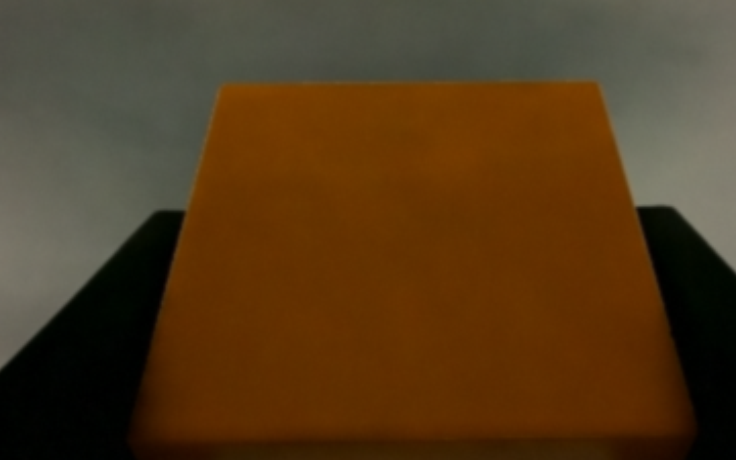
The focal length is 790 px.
Estimate depth: the orange block seen at (324, 373). Round it.

6 cm

How far do you reckon the point at (191, 17) is from the orange block seen at (324, 373)? Round it.

8 cm

I want to know how far the point at (191, 17) is from the camera. Round it.

12 cm

What's the z-distance of the point at (645, 297) from the camera? Round it.

6 cm

